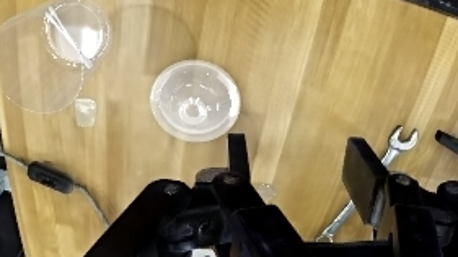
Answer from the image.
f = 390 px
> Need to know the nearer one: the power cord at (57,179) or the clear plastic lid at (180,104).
The clear plastic lid.
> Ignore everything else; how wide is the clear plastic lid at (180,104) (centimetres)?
9.3cm.
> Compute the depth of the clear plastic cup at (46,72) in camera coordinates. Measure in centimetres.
36.2cm.
